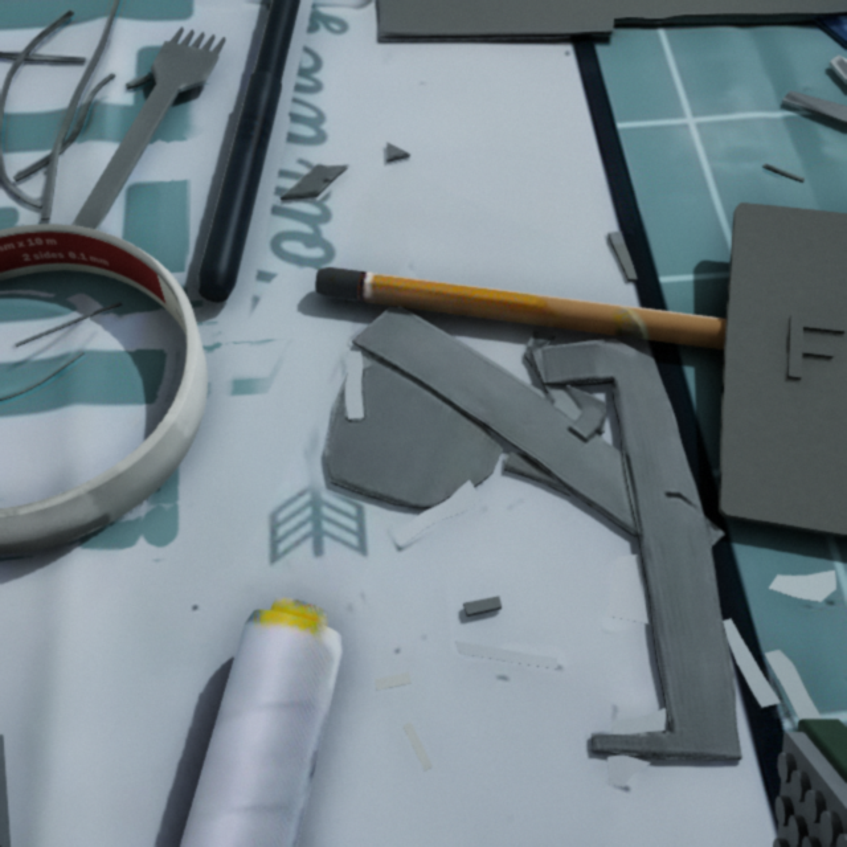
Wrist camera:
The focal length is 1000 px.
Verify: TCP axis passes within 1 in of the white thread spool. (yes/no)

No

Please give the horizontal and the vertical move that line up the jaws with the flat grey scrap located at <447, 445>. [inches]

0.4 in to the right, then 0.8 in up

Is the target, the orange pencil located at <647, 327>, left or right of where the fingers are?

Right

How far must I translate sideways so my jaws align with the scrap located at <626, 766>, in inches?

1.8 in to the right

What is the projected distance from the fingertips to the flat grey scrap located at <447, 445> along the approach direction, in inches?

~4.8 in

